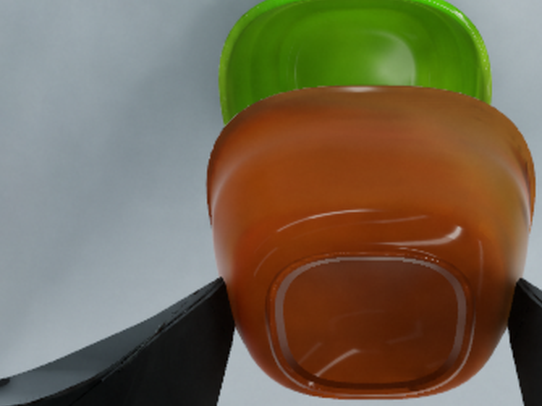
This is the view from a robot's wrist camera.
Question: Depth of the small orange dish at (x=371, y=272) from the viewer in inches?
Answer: 5in

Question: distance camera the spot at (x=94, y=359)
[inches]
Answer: 4in

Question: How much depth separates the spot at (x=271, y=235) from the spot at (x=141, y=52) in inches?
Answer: 5in

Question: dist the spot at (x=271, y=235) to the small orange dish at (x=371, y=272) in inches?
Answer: 1in

